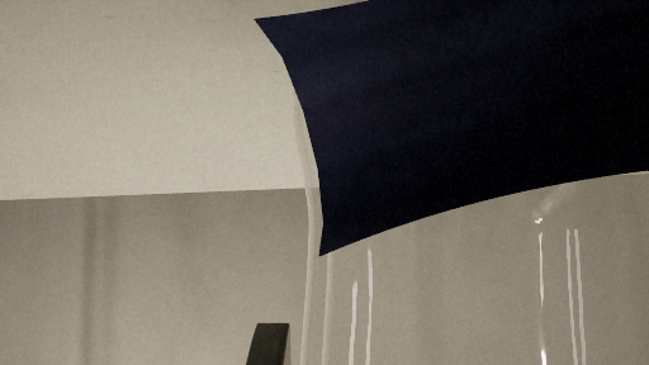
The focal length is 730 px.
Along the viewing direction, how far away is the spot at (56,161)? Use cm. Number only. -> 37
Could you estimate how far the spot at (72,287) is from the camera? Use cm. Number only. -> 83
I'm wondering how far the spot at (72,287) is from the spot at (56,161). Use cm. Number only. -> 51
